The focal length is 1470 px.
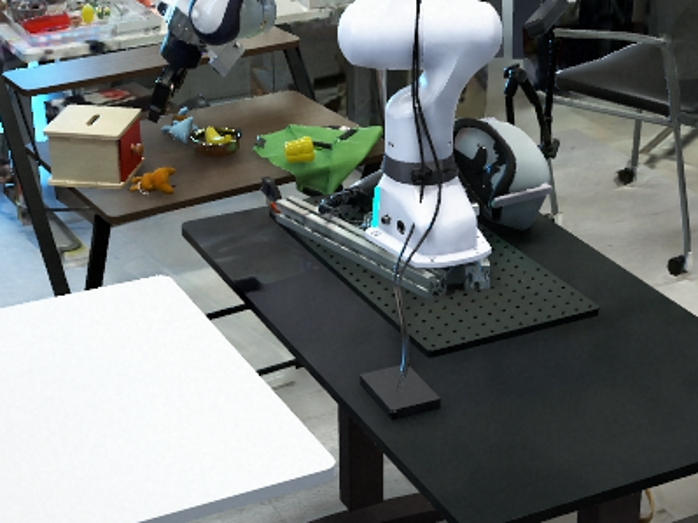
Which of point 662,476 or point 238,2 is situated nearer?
point 662,476

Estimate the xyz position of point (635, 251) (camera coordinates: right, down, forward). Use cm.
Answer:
(82.1, -3.0, 418.0)

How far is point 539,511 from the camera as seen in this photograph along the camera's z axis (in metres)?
1.809

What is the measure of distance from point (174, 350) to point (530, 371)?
1.712 feet

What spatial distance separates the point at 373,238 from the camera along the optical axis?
2387 millimetres

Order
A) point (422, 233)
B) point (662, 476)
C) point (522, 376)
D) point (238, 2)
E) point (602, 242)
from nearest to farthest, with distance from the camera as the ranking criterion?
1. point (662, 476)
2. point (522, 376)
3. point (422, 233)
4. point (238, 2)
5. point (602, 242)

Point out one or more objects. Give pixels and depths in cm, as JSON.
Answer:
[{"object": "yellow pepper", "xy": [293, 149], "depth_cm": 286.2}, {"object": "orange plush toy", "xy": [158, 181], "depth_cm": 274.2}, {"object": "wooden box", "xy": [91, 144], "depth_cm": 275.8}, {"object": "silver pot", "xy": [200, 135], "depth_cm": 298.0}]

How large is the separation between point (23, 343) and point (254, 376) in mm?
364

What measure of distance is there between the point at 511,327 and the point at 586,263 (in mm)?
294

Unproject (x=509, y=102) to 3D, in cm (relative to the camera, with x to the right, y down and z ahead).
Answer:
(29.2, -28.9, 265.4)

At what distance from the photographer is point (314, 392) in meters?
3.468

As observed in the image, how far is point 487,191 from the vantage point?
255.4cm

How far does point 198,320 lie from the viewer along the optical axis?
2240mm

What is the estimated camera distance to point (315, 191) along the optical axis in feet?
9.411

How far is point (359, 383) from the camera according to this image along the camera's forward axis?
6.881 ft

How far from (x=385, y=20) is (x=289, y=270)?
1.503 ft

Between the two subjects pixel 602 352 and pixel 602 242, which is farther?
pixel 602 242

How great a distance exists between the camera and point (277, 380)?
3524 millimetres
